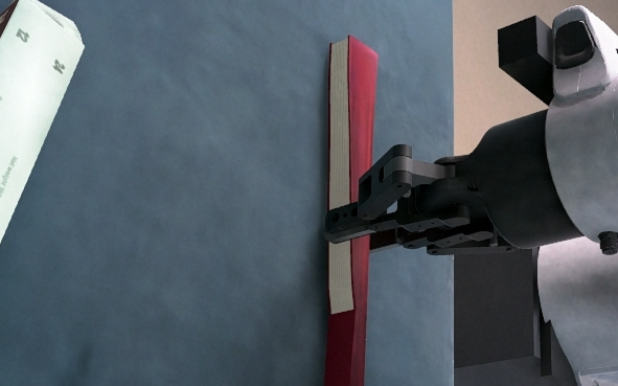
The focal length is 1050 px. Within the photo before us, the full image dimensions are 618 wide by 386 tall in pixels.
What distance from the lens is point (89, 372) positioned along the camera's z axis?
519 mm

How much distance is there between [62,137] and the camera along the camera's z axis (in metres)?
0.542

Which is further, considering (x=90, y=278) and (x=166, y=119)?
(x=166, y=119)

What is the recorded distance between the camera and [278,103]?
0.686m

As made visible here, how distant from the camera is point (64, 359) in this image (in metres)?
0.510

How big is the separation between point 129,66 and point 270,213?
0.130m

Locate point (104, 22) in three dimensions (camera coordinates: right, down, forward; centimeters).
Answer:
(-11.4, -9.5, 58.4)

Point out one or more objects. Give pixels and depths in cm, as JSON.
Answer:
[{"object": "dark red folded fan", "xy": [344, 148], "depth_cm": 70.4}]

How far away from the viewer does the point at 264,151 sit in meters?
0.663

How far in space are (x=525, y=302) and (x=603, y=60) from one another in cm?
36.9

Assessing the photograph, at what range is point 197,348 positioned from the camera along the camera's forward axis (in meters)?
0.578

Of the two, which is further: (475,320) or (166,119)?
(475,320)

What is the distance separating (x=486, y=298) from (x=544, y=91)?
339 millimetres

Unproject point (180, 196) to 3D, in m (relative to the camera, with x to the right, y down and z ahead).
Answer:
(-0.073, 0.002, 0.597)

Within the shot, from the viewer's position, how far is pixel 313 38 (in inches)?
28.85

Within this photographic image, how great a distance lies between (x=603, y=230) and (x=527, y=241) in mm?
48

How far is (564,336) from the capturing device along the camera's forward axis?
2.886 ft

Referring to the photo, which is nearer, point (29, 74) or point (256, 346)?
point (29, 74)
